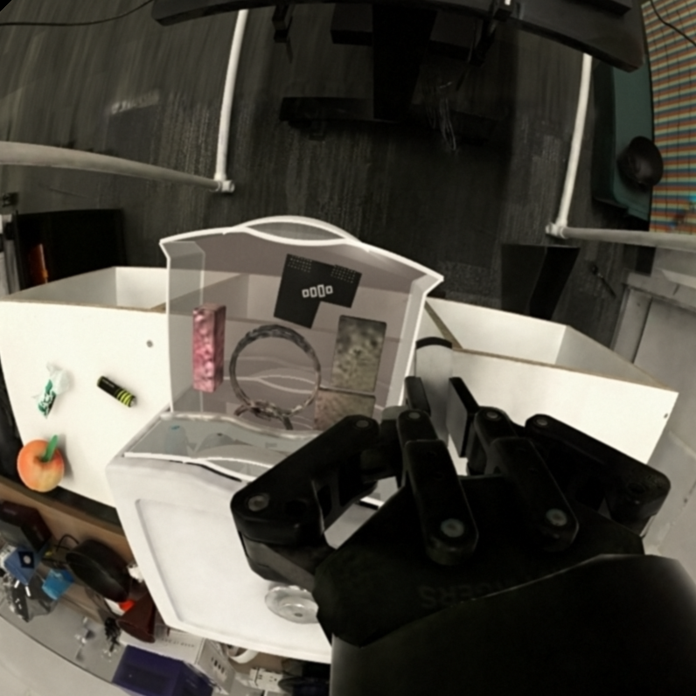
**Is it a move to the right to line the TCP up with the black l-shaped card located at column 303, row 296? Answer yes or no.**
No.

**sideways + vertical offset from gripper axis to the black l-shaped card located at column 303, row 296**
Left: 69 millimetres and up: 37 millimetres.

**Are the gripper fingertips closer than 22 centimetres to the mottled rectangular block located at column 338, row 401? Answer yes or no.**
Yes.

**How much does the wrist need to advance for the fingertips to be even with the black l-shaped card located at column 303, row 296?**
62 millimetres.

